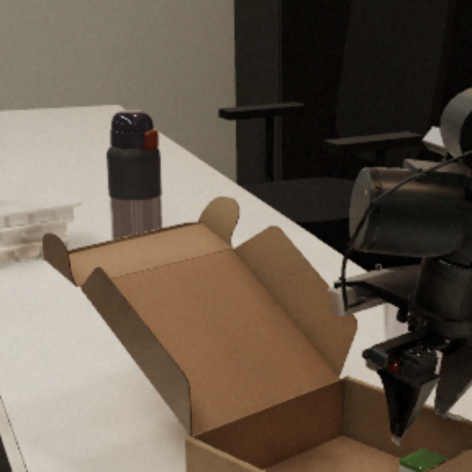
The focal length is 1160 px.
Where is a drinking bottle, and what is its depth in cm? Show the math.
Position in the image: (136, 207)
Opposite edges: (108, 175), (160, 172)
Span in the image = sqrt((160 - 108)**2 + (175 - 172)**2) = 52 px
Actual span ~ 7.4 cm
Distance from the camera = focal length * actual span / span in the image = 1160 * 7.4 / 52 = 165.1 cm
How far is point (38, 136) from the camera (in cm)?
265.6
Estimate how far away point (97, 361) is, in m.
1.332
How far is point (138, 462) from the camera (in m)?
1.087
